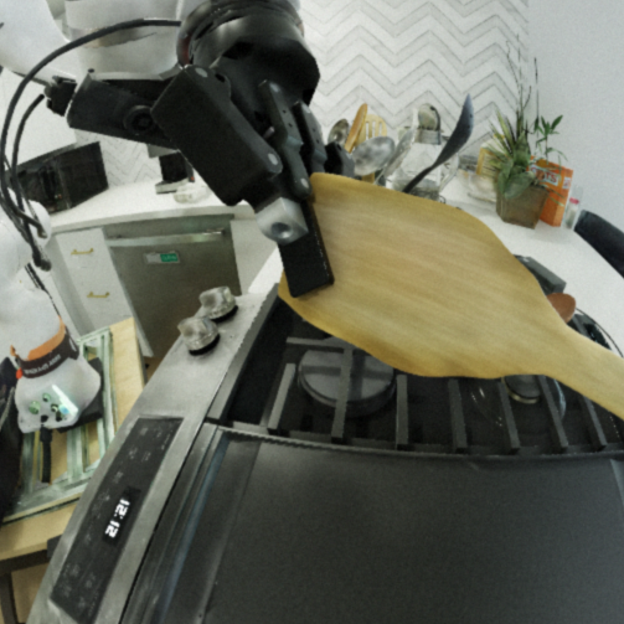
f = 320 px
- the surface at (352, 338) depth estimate (cm): 12.6
- distance camera to the stove grate at (333, 346) (cm): 36.7
- further back: the black slotted spoon at (459, 139) or the range knob at (222, 302): range knob
- camera range to the griddle plate at (349, 550) (cm): 19.1
- the wooden utensil at (401, 258) z distance from camera (cm): 11.2
